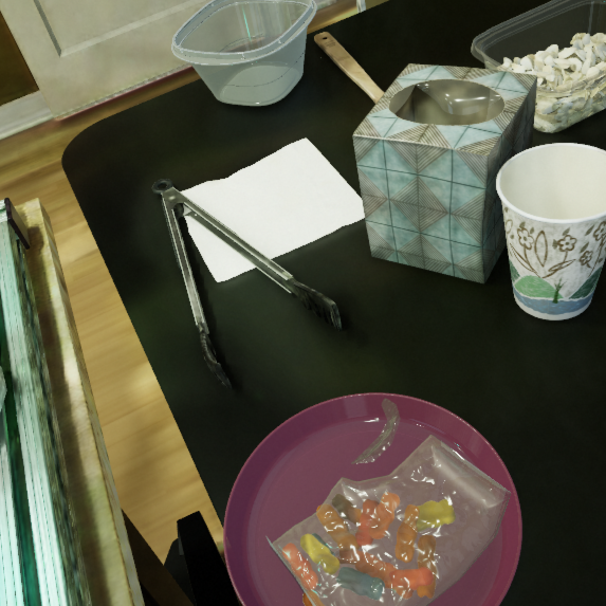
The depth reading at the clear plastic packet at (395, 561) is 43 cm.
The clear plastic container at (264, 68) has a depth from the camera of 82 cm.
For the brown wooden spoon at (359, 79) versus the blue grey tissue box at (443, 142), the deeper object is the brown wooden spoon.
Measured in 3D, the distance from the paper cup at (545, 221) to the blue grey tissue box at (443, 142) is 10 cm.
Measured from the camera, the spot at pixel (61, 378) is 54 cm away.
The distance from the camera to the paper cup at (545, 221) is 48 cm.
